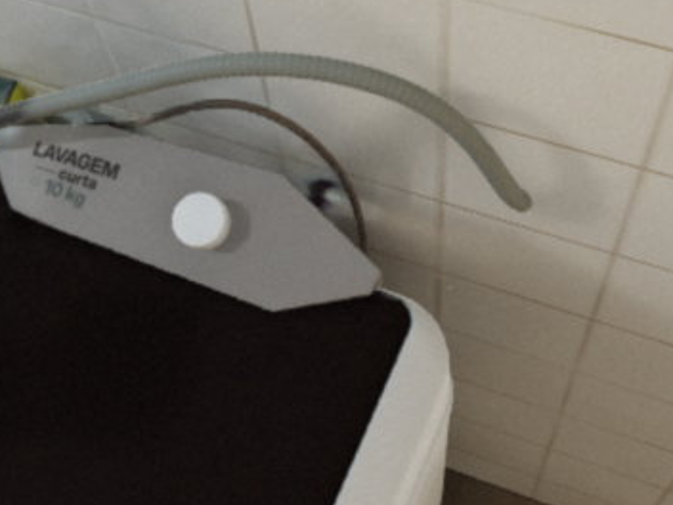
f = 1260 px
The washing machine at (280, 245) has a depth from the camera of 98.6 cm.
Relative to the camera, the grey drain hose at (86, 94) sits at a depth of 95.0 cm.
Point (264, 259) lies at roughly 98.5 cm from the camera.
